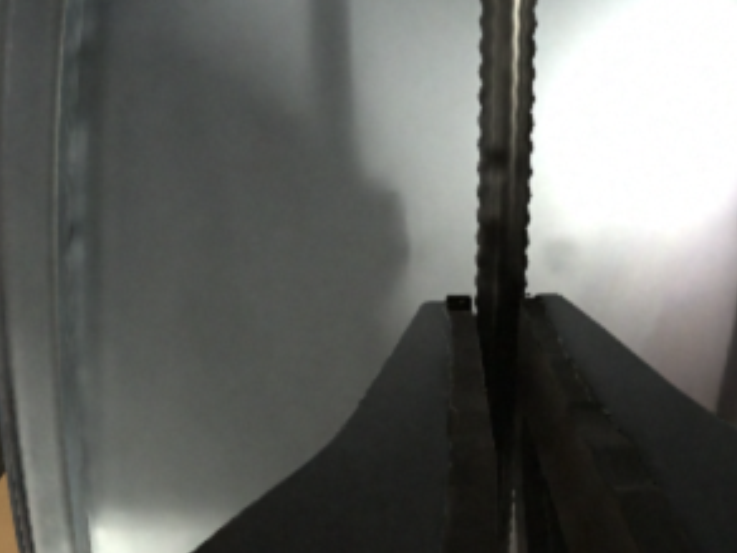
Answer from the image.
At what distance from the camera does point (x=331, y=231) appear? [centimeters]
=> 11.7
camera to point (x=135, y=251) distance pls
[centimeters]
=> 11.8
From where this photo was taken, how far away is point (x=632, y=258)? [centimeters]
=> 11.8
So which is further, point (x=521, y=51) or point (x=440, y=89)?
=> point (x=440, y=89)
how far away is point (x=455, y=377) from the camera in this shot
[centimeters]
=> 6.0
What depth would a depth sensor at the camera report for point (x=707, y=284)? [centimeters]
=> 11.9
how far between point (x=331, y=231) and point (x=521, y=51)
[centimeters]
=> 5.5
